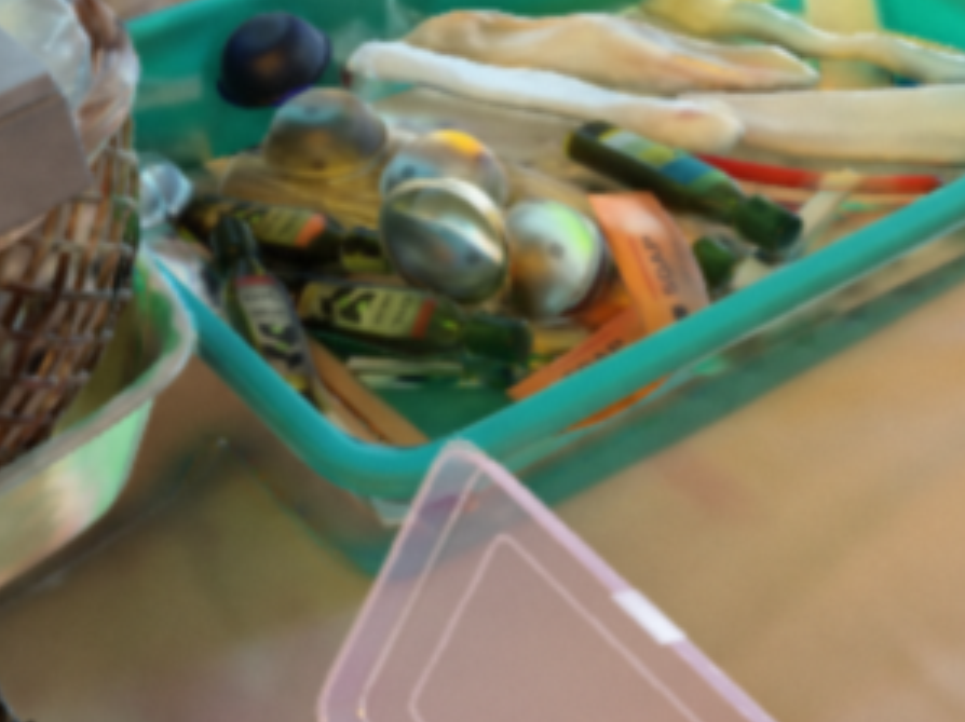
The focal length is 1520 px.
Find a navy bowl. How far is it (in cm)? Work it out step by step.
Pixel: (247, 76)
Edges: (220, 61), (329, 61)
Apparent size = 329 - 220 = 109 px
Real size ~ 5.1 cm
Distance = focal length * real size / apparent size = 1520 * 5.1 / 109 = 71.1 cm
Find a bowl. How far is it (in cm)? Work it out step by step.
Pixel: (299, 131)
Edges: (265, 134), (387, 134)
Apparent size = 387 - 265 = 122 px
Real size ~ 5.7 cm
Distance = focal length * real size / apparent size = 1520 * 5.7 / 122 = 71.0 cm
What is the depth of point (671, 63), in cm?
72.0
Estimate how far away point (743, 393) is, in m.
0.62
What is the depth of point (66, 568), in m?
0.56
